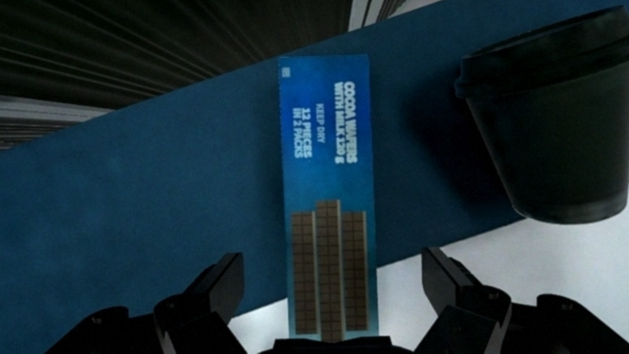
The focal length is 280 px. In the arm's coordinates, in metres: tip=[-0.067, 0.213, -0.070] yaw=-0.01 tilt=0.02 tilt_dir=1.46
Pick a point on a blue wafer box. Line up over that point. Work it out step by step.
Blue wafer box: pixel (340, 127)
Going straight down, the gripper lands at: (332, 247)
Offset right in the image: about 0.006 m
Offset up in the image: about 0.068 m
Image right, in the arm's axes = (cos(yaw), sin(yaw)) = (cos(-0.01), sin(-0.01)) = (1.000, -0.010)
Image up, in the arm's axes = (-sin(yaw), cos(yaw)) = (0.010, 1.000)
Move = offset right * image right + offset up * image up = 0.006 * (1.000, -0.010) + 0.068 * (0.010, 1.000) = (0.007, 0.068) m
Target = tip + move = (-0.067, 0.213) + (0.007, 0.068) = (-0.060, 0.281) m
Distance to move = sqrt(0.007^2 + 0.068^2) = 0.068 m
Lined up before the move (within 0.02 m)? 0.068 >= 0.02, so no
